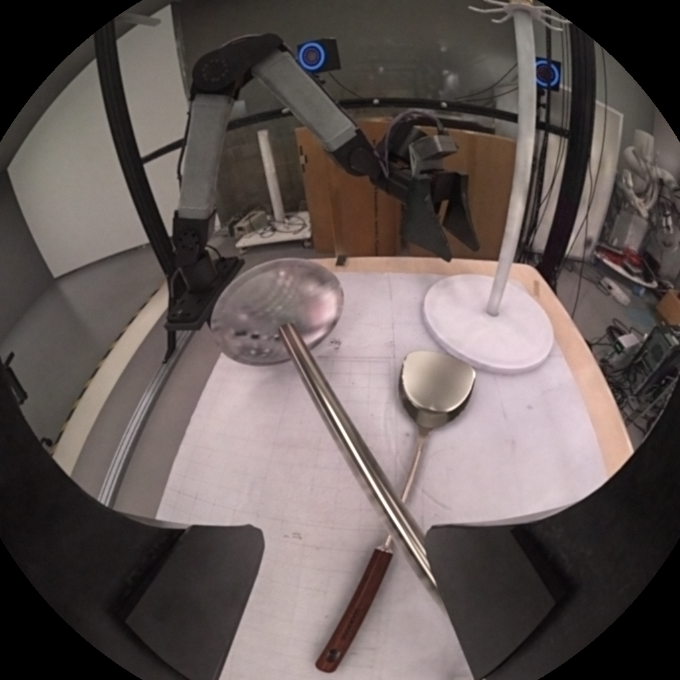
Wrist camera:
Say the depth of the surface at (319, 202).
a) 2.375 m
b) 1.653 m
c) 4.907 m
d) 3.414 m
b

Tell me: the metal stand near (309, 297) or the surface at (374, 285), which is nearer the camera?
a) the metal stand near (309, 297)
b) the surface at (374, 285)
a

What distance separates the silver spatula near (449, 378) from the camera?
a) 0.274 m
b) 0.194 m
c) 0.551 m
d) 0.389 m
a

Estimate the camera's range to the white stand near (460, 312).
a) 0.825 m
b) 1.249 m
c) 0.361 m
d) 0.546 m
c

